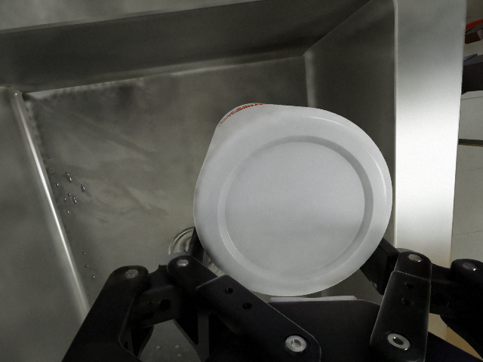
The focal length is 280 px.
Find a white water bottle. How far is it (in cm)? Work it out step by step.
Position in the image: (262, 175)
Endpoints: (197, 182), (388, 220)
Size in the image = √((388 − 197)² + (220 − 182)²) = 195 px
True size ≈ 8.7 cm
Depth = focal length × true size / size in the image = 280 × 8.7 / 195 = 12.5 cm
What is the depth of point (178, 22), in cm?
29.7
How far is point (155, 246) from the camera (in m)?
0.601
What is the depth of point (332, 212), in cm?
12.6
